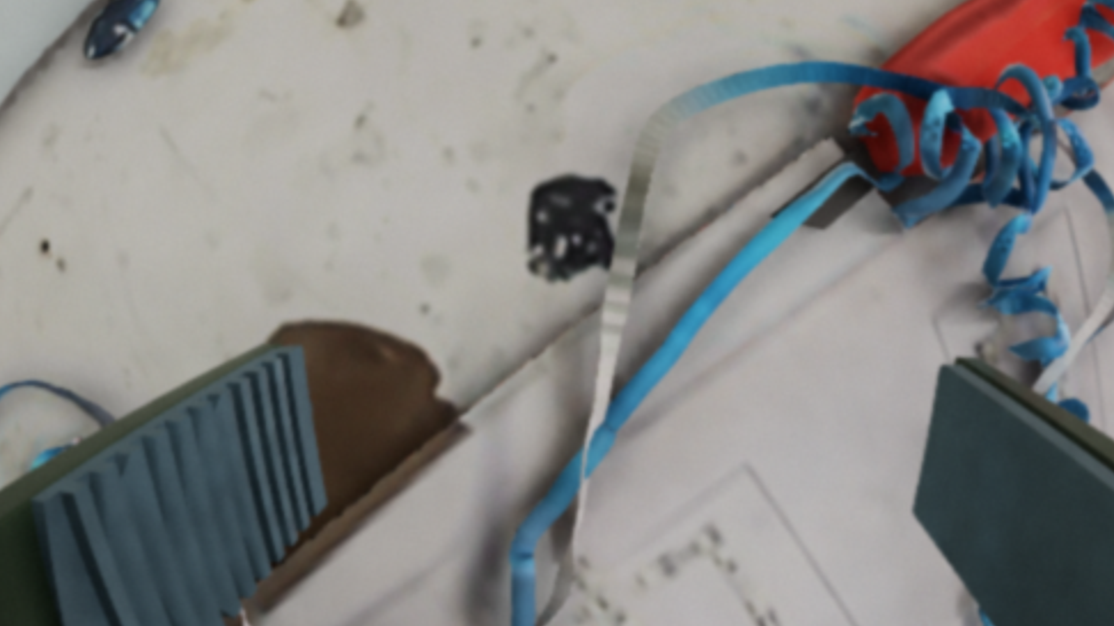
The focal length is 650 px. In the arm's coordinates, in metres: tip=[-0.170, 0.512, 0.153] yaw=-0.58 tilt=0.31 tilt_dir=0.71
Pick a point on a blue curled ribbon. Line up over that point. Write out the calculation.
Blue curled ribbon: at (938, 198)
Where the gripper would land: (594, 408)
Gap right in the image ≈ 0.087 m
Gap up in the image ≈ 0.056 m
Image right, in the arm's axes = (cos(yaw), sin(yaw)) = (cos(-0.58), sin(-0.58)) = (0.836, -0.548)
Image up, in the arm's axes = (-sin(yaw), cos(yaw)) = (0.548, 0.836)
Move = gap right × image right + gap up × image up = 0.087 × (0.836, -0.548) + 0.056 × (0.548, 0.836) = (0.103, -0.001) m
Goal = tip + move = (-0.170, 0.512) + (0.103, -0.001) = (-0.067, 0.511) m
Distance to move = √(0.103² + (-0.001)²) = 0.103 m
Lined up before the move (within 0.02 m)? 0.103 ≥ 0.02, so no
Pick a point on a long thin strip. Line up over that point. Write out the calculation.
Long thin strip: at (725, 88)
Where the gripper would land: (594, 408)
Gap right in the image ≈ 0.028 m
Gap up in the image ≈ 0.074 m
Image right, in the arm's axes = (cos(yaw), sin(yaw)) = (cos(-0.58), sin(-0.58)) = (0.836, -0.548)
Image up, in the arm's axes = (-sin(yaw), cos(yaw)) = (0.548, 0.836)
Move = gap right × image right + gap up × image up = 0.028 × (0.836, -0.548) + 0.074 × (0.548, 0.836) = (0.064, 0.047) m
Goal = tip + move = (-0.170, 0.512) + (0.064, 0.047) = (-0.106, 0.559) m
Distance to move = √(0.064² + 0.047²) = 0.079 m
Lined up before the move (within 0.02 m)? 0.079 ≥ 0.02, so no
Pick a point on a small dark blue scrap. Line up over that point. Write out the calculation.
Small dark blue scrap: at (136, 1)
Where the gripper would land: (594, 408)
Gap right in the image ≈ -0.155 m
Gap up in the image ≈ 0.128 m
Image right, in the arm's axes = (cos(yaw), sin(yaw)) = (cos(-0.58), sin(-0.58)) = (0.836, -0.548)
Image up, in the arm's axes = (-sin(yaw), cos(yaw)) = (0.548, 0.836)
Move = gap right × image right + gap up × image up = -0.155 × (0.836, -0.548) + 0.128 × (0.548, 0.836) = (-0.059, 0.192) m
Goal = tip + move = (-0.170, 0.512) + (-0.059, 0.192) = (-0.229, 0.704) m
Distance to move = √((-0.059)² + 0.192²) = 0.201 m
Lined up before the move (within 0.02 m)? 0.201 ≥ 0.02, so no
